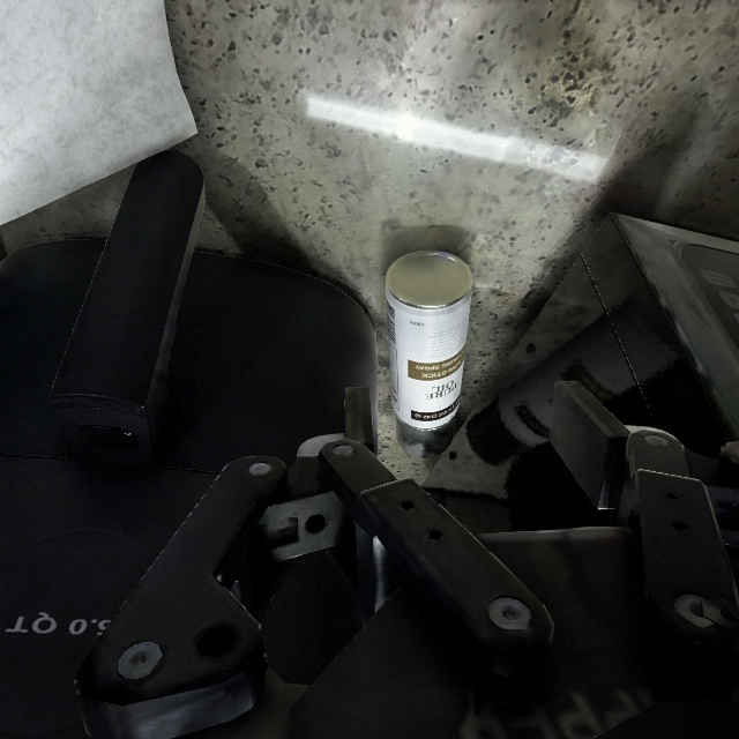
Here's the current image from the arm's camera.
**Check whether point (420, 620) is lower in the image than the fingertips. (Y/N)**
Y

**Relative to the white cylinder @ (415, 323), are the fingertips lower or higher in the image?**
lower

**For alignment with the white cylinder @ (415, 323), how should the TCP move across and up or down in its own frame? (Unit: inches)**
0.1 inches right / 0.5 inches down

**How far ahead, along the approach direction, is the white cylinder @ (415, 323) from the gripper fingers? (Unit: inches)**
5.5 inches

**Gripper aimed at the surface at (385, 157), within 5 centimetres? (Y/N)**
N

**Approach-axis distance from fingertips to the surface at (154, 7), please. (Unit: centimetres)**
10.8 centimetres

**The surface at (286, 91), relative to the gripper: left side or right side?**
left

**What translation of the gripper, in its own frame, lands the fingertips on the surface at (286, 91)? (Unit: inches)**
2.6 inches left / 4.2 inches up / 5.2 inches forward

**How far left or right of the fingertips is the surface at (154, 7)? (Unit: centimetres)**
11.6 centimetres left

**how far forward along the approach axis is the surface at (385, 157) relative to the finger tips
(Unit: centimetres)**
14.8 centimetres

